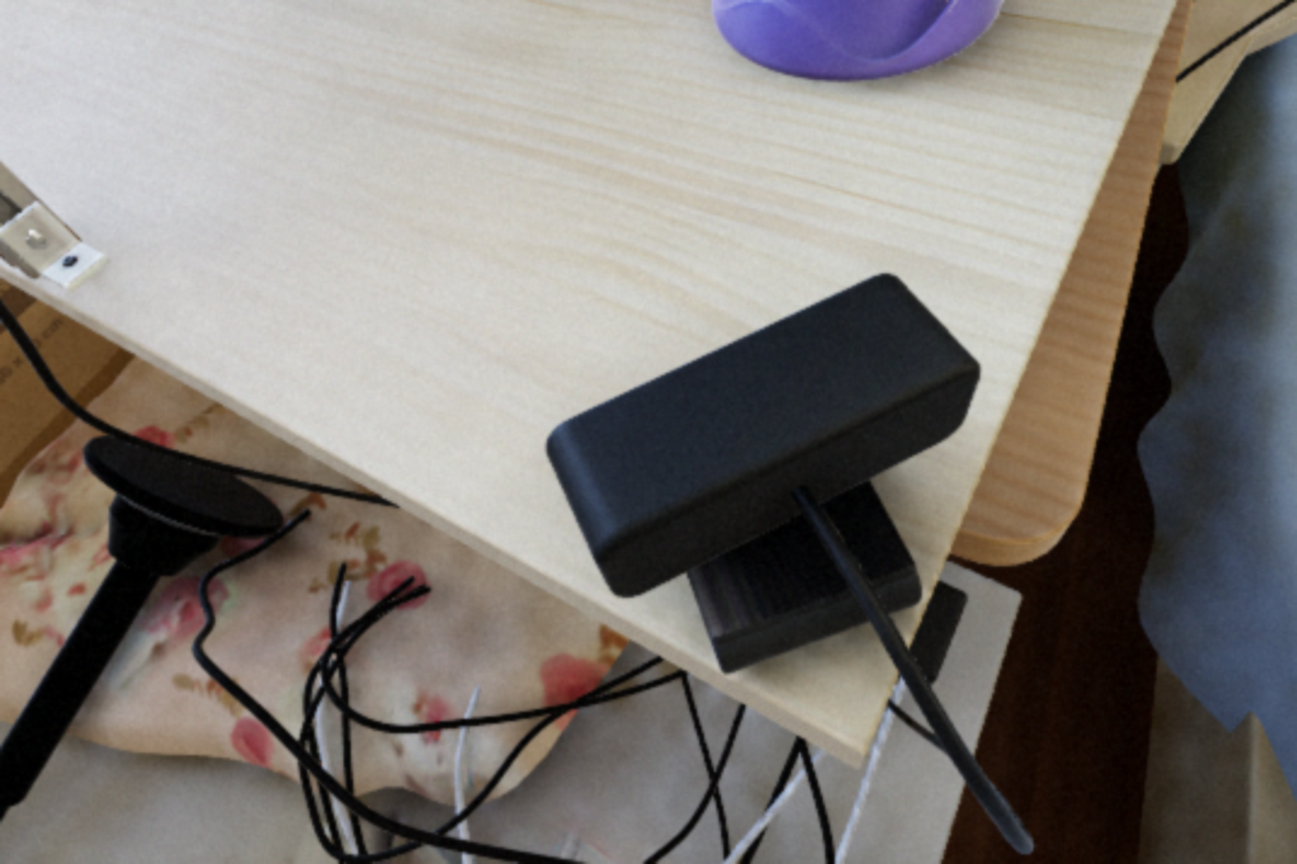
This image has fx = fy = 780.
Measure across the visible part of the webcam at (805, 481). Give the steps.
True size ≈ 7.8 cm
Edges: (602, 577), (970, 404)
Size in the image = √((970 - 602)² + (577 - 404)²) = 407 px
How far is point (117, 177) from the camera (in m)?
0.293
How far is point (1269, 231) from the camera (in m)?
0.515
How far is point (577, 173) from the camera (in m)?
0.257
